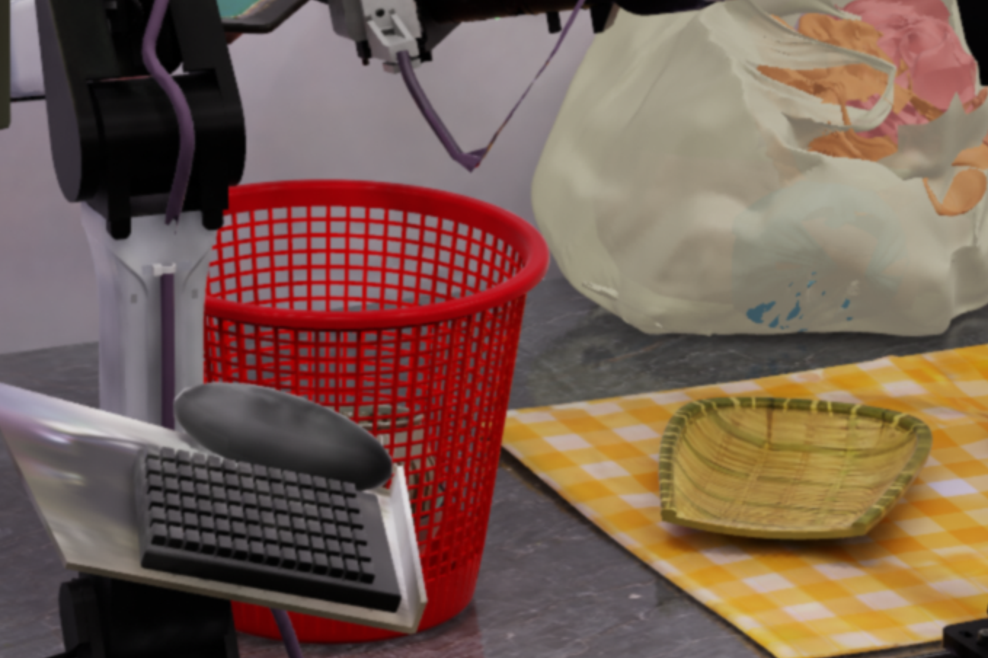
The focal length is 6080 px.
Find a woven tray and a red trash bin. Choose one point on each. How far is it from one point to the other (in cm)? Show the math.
Woven tray: at (818, 447), depth ≈ 389.2 cm
Red trash bin: at (459, 577), depth ≈ 361.8 cm
Offset across the image ≈ 22.3 cm
Depth offset = 389.2 - 361.8 = 27.4 cm
Distance = √(offset across the image² + depth offset²) = √(22.3² + 27.4²) = 35.3 cm
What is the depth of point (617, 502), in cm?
381.2
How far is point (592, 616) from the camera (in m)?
3.648
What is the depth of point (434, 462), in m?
3.639
